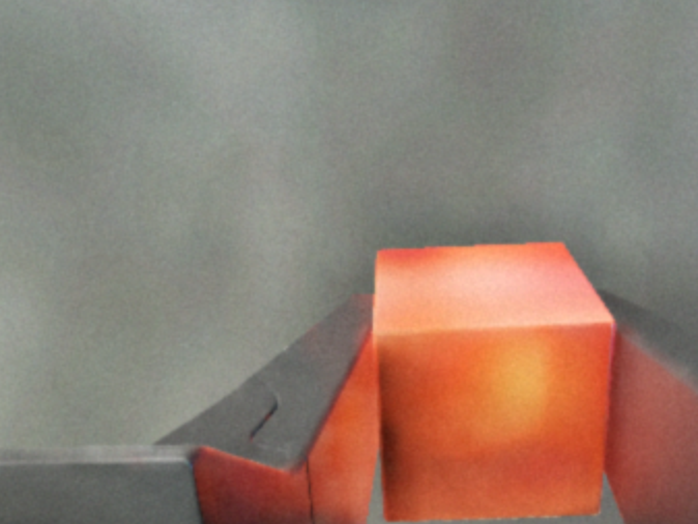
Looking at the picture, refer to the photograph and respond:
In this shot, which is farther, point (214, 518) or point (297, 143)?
point (297, 143)

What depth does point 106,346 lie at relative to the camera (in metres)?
0.15

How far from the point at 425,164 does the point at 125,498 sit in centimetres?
10.2

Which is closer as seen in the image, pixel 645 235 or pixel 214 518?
pixel 214 518

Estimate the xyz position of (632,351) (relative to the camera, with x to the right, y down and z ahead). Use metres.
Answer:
(0.034, 0.011, 0.083)

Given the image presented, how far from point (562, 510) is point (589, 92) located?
72mm

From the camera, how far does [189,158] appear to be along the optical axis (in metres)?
0.13

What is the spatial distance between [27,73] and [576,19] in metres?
0.10

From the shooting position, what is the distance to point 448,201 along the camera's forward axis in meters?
0.13

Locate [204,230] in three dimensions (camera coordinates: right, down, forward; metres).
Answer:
(-0.027, -0.006, 0.139)

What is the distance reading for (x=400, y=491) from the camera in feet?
0.31

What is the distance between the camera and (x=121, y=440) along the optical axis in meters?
0.16

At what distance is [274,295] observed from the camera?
5.61 inches

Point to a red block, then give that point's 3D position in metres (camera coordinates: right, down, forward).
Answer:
[508, 361], at (0.020, 0.012, 0.088)

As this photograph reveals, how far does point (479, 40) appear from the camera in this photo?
0.12 metres

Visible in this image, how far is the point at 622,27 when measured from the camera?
121 mm

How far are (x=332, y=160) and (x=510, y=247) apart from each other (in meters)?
0.04
